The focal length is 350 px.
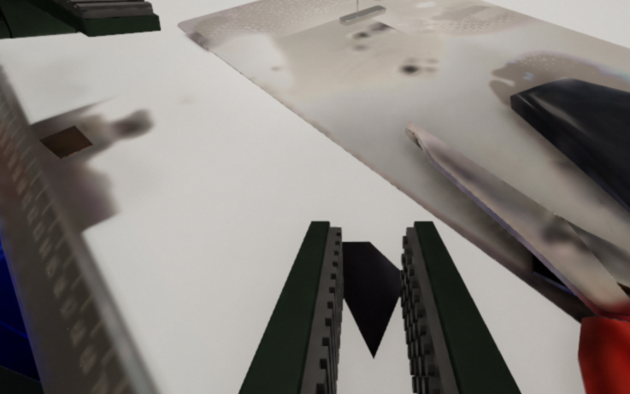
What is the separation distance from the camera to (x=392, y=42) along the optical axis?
0.207m

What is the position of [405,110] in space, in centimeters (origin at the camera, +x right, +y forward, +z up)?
(4.2, 15.8, 3.9)

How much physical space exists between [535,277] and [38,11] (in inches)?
8.69

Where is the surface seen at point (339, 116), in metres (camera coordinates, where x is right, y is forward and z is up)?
(0.012, 0.159, 0.035)

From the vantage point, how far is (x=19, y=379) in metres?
0.559

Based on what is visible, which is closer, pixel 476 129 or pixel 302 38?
pixel 476 129

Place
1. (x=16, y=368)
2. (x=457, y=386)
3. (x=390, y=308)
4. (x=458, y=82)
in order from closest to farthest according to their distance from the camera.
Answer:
(x=457, y=386) < (x=390, y=308) < (x=458, y=82) < (x=16, y=368)

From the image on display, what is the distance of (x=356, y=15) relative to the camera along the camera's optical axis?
0.212 m

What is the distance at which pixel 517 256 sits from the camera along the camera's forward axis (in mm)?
98

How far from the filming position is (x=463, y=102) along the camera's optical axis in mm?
158

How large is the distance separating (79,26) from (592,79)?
0.702ft

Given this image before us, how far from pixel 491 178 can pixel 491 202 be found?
0.037ft

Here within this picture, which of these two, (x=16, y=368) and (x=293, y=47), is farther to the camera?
(x=16, y=368)

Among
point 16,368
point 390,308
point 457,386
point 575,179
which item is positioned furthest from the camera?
point 16,368

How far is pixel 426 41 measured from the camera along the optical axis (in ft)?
0.672

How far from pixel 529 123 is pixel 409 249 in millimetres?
105

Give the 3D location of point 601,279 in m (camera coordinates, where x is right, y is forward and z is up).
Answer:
(0.073, 0.078, -0.021)

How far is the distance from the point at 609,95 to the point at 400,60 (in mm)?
99

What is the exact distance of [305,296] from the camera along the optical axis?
0.205 feet

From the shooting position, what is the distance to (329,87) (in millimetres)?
177

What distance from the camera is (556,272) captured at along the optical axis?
0.082 meters

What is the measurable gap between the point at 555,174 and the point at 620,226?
2.8cm

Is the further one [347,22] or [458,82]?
[347,22]
